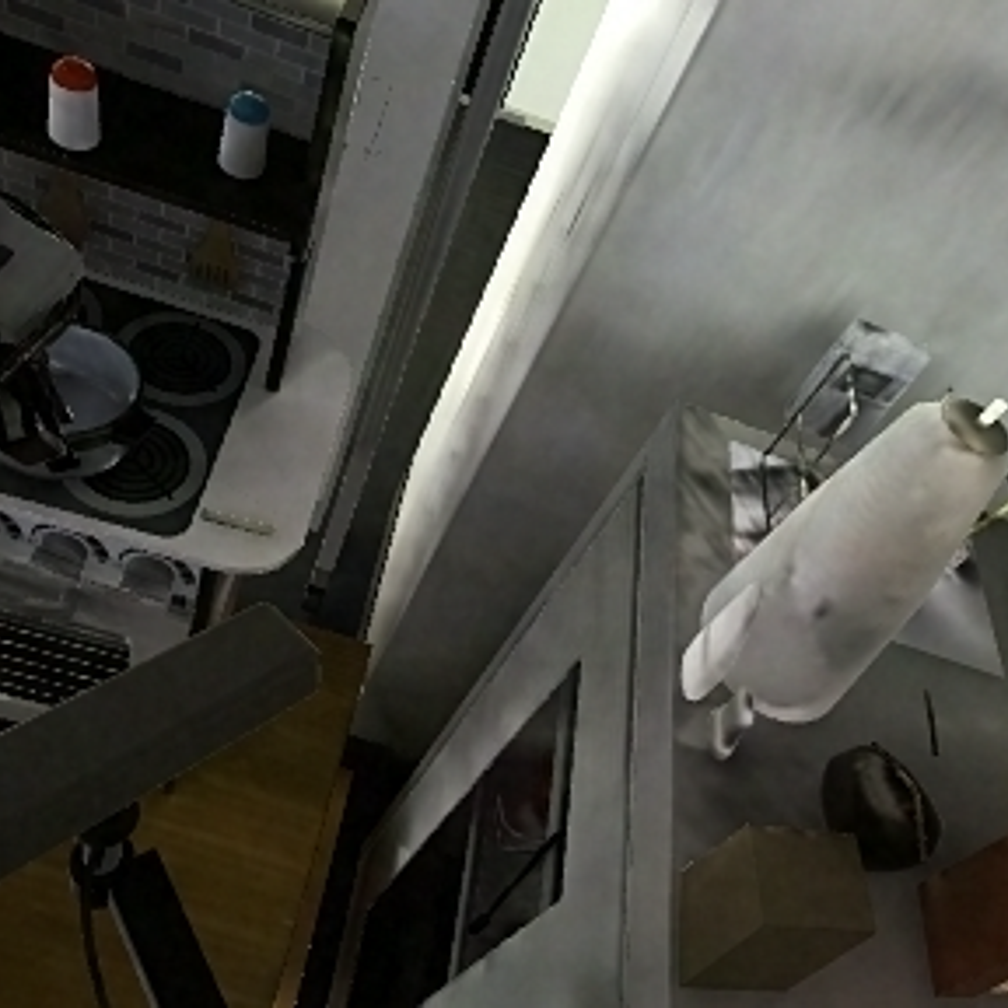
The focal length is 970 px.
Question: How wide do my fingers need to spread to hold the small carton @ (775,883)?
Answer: Approx. 92 mm

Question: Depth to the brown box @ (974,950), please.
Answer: Approx. 501 mm

